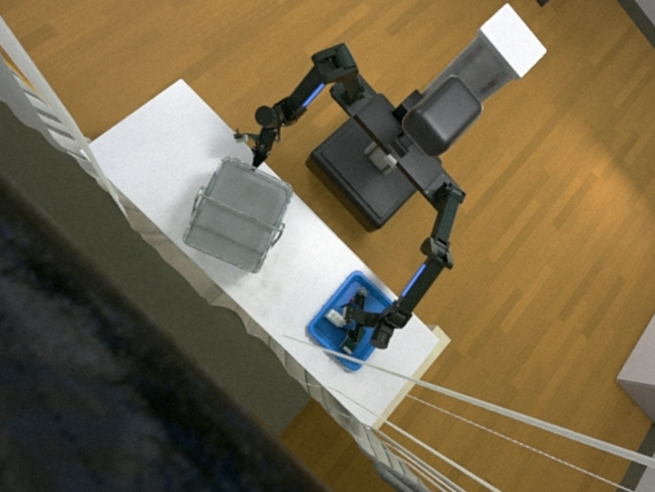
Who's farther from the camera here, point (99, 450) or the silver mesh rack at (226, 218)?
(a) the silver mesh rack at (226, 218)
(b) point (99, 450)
a
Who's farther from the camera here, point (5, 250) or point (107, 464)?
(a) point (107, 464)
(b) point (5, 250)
b
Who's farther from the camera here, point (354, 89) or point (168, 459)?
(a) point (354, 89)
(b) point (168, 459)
a
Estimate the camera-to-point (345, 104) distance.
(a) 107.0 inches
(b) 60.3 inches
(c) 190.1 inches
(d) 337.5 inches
b
